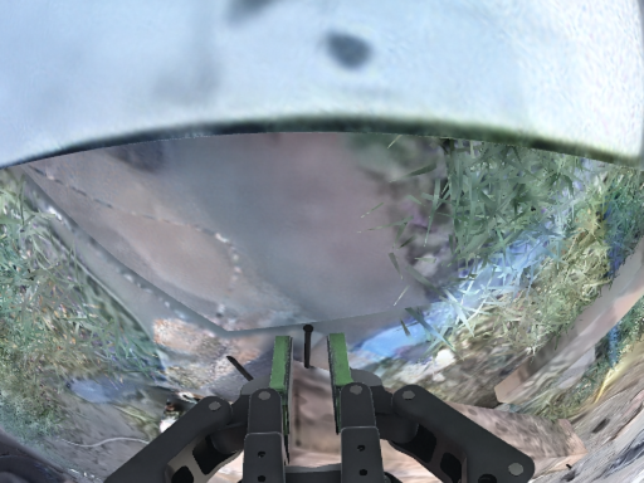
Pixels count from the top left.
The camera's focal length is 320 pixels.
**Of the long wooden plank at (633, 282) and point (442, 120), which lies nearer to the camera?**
Point (442, 120).

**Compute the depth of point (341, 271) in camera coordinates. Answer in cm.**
About 13.4 centimeters.

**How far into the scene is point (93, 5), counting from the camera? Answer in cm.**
About 4.5 centimeters.

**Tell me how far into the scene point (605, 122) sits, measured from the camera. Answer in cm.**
About 5.7 centimeters.

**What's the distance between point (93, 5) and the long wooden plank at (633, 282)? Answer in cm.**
About 27.0 centimeters.

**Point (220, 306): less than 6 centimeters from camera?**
Nope.

